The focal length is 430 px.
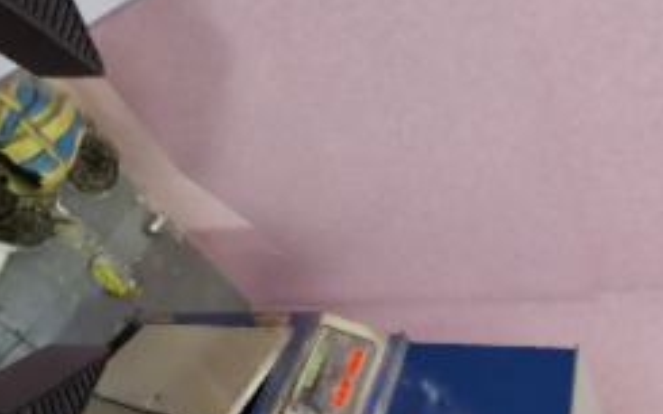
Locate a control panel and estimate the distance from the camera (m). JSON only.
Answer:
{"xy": [331, 355], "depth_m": 0.692}

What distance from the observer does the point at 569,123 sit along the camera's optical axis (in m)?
0.774

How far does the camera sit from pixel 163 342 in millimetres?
900

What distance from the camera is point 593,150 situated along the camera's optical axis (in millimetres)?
792

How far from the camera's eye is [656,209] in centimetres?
83.2

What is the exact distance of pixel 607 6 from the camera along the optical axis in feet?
2.176

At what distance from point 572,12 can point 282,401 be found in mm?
661

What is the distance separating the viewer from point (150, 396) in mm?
724

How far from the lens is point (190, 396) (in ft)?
2.230

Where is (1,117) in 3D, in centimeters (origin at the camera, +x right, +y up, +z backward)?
(-60.0, 15.3, -69.3)

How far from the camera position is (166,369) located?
0.790 m

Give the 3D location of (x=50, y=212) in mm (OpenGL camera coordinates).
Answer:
(-722, -20, -960)
